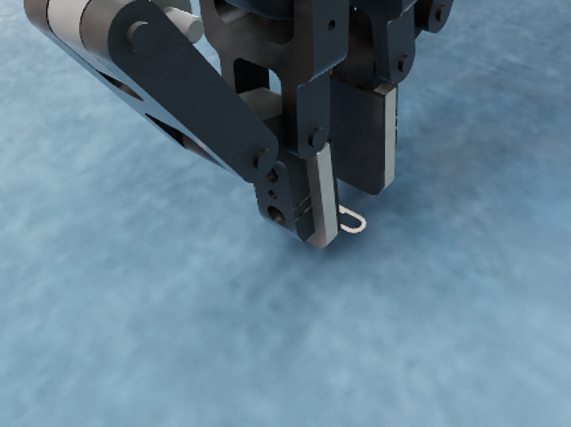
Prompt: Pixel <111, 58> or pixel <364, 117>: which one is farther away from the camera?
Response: pixel <364, 117>

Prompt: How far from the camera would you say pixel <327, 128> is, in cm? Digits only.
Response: 16.7

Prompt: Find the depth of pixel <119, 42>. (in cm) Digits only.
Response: 10.8

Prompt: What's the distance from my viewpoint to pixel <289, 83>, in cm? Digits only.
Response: 15.1

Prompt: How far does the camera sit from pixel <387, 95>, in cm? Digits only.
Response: 18.5

